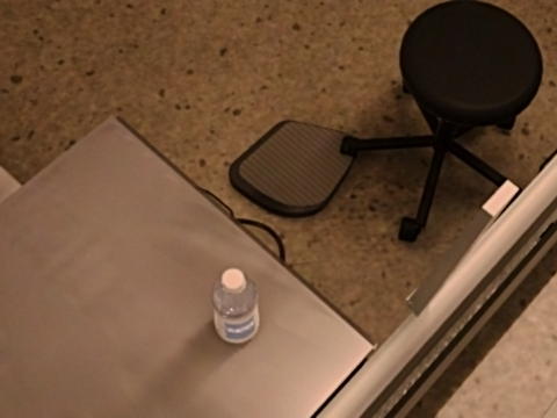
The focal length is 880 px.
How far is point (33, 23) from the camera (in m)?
2.54
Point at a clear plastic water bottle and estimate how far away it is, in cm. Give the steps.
Pixel: (230, 308)
Edges: (213, 309), (257, 307)
Size in pixels = sqrt((257 - 213)**2 + (309 - 307)**2) = 44 px
Actual size ~ 6.1 cm
Depth = focal length * actual size / size in pixels = 880 * 6.1 / 44 = 122.0 cm
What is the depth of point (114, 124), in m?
1.50
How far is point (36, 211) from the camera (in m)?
1.41
